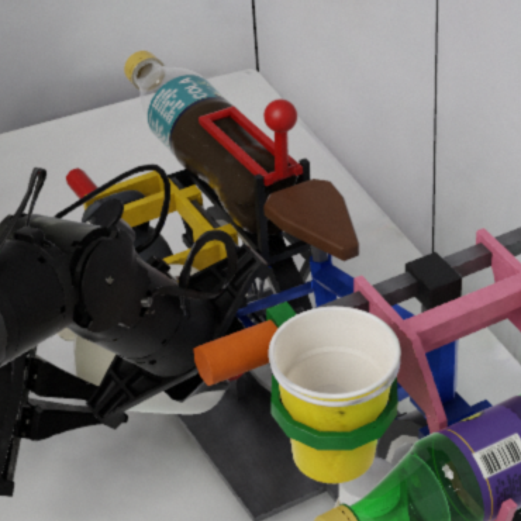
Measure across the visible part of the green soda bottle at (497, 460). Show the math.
Physical size ~ 6.1 cm
Endpoints: (475, 414), (520, 507)
Size in the image = sqrt((520 - 475)**2 + (507 - 414)**2) = 103 px
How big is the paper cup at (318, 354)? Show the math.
Physical size ~ 7.4 cm
Endpoints: (268, 354), (400, 354)
Size in the image = 400 - 268 = 132 px
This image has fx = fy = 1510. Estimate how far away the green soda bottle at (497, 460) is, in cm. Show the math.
Depth = focal length * physical size / size in the image = 1510 * 6.1 / 103 = 89.4 cm
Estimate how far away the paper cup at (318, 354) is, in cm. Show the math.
Depth = focal length * physical size / size in the image = 1510 * 7.4 / 132 = 84.7 cm
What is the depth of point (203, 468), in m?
1.239
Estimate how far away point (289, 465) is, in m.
1.232
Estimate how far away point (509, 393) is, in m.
1.315
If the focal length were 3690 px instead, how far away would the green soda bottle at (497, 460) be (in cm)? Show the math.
Depth = focal length * physical size / size in the image = 3690 * 6.1 / 103 = 218.5 cm
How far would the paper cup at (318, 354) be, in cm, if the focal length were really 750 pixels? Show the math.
Depth = focal length * physical size / size in the image = 750 * 7.4 / 132 = 42.0 cm
